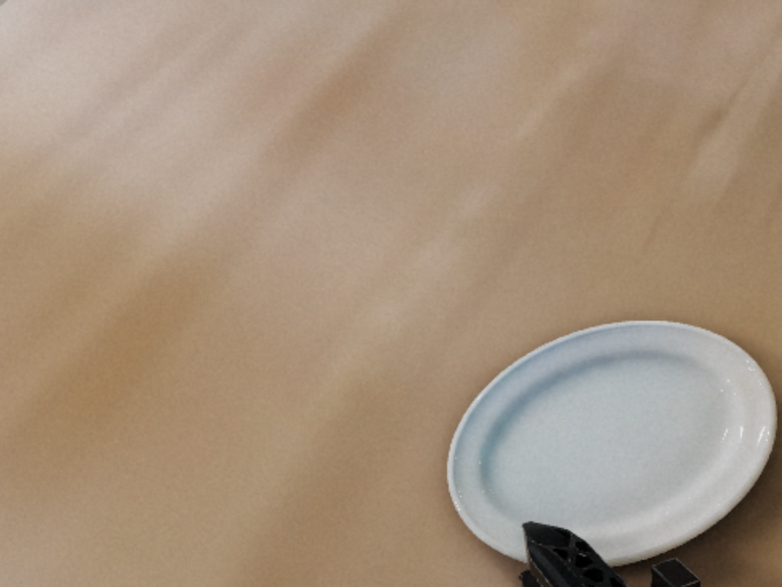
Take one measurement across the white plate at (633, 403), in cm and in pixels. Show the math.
Actual size ~ 17.7 cm
Edge pixels: (451, 498), (772, 391)
Apparent size = sqrt((772 - 451)**2 + (498 - 391)**2) = 338 px
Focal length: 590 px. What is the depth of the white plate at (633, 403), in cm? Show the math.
Distance from the camera = focal length * actual size / apparent size = 590 * 17.7 / 338 = 30.9 cm
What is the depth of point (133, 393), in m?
0.42
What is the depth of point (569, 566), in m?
0.24
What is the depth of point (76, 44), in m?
0.72
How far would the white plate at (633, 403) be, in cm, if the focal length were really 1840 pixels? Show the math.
Distance from the camera = focal length * actual size / apparent size = 1840 * 17.7 / 338 = 96.4 cm
